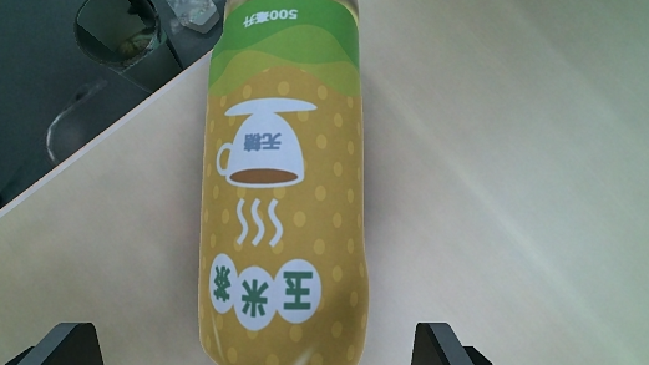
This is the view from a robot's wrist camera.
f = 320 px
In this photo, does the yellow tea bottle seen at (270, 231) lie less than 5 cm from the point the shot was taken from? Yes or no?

No.

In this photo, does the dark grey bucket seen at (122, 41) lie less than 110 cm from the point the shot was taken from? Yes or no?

Yes.

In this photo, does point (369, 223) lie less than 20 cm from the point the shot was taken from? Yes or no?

Yes.

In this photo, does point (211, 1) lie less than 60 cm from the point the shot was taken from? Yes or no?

No.

